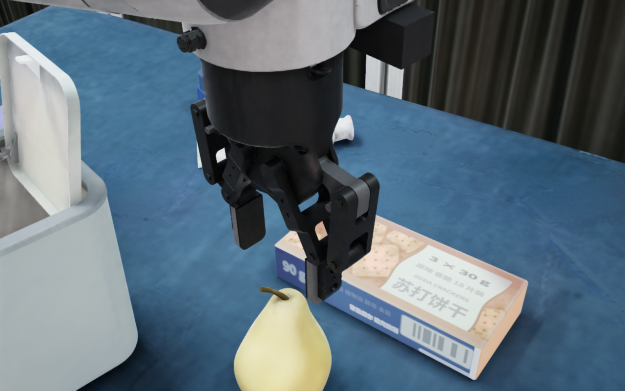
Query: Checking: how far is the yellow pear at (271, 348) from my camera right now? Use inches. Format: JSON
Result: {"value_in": 19}
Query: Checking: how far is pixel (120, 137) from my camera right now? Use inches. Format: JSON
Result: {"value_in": 33}
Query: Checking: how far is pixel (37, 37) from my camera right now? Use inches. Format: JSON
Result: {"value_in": 41}
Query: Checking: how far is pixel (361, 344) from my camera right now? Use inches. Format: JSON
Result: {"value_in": 23}
